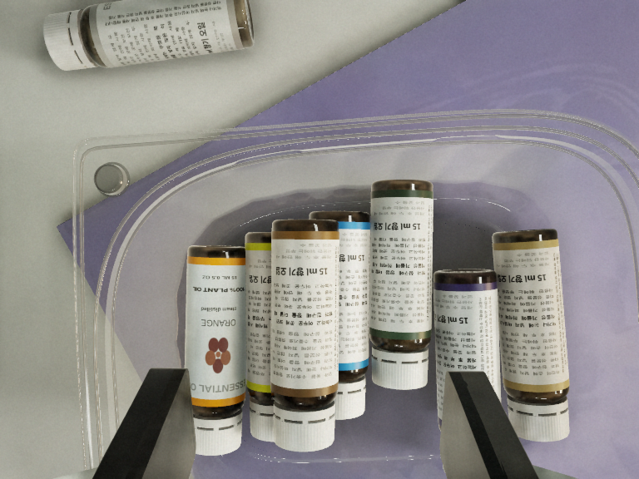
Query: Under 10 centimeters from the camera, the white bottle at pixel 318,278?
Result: No
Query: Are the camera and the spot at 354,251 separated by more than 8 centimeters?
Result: Yes
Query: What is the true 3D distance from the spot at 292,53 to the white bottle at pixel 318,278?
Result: Approximately 10.3 centimeters
